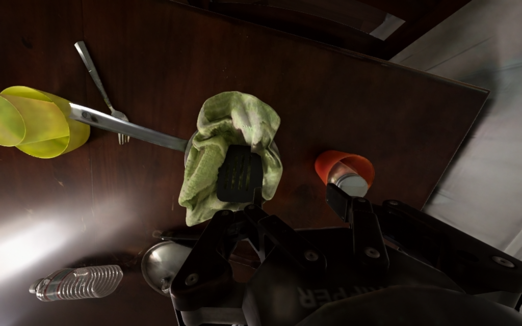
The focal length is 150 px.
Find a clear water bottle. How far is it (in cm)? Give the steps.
Position in the image: (72, 287)
Edges: (78, 267), (80, 298)
Apparent size = √((80 - 78)² + (298 - 267)²) = 31 px
True size ≈ 7.1 cm
Depth = focal length · true size / apparent size = 150 · 7.1 / 31 = 34.4 cm
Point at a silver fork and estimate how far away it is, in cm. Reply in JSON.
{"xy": [82, 47], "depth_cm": 27.1}
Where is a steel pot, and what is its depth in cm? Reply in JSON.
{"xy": [165, 141], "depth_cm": 24.4}
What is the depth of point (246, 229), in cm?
11.0
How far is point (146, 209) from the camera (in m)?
0.361
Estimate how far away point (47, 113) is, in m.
0.250
